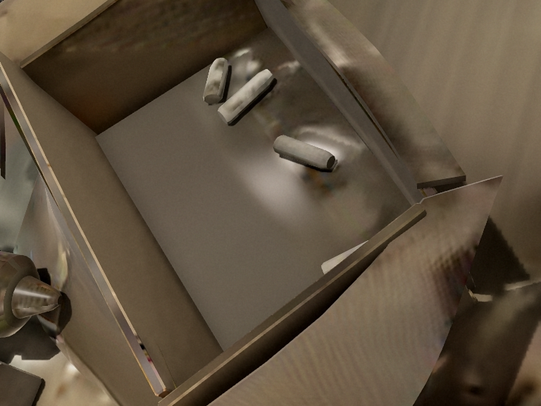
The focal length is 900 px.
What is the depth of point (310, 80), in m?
0.316
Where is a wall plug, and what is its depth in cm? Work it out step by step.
Location: (312, 153)
Opposite edges: (274, 141), (333, 163)
Span in pixels = √((333 - 274)² + (163 - 141)²) = 63 px
Physical span ≈ 2.2 cm
Depth = focal length × physical span / span in pixels = 900 × 2.2 / 63 = 31.4 cm
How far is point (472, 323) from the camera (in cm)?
27.7
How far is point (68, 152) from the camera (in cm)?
28.9
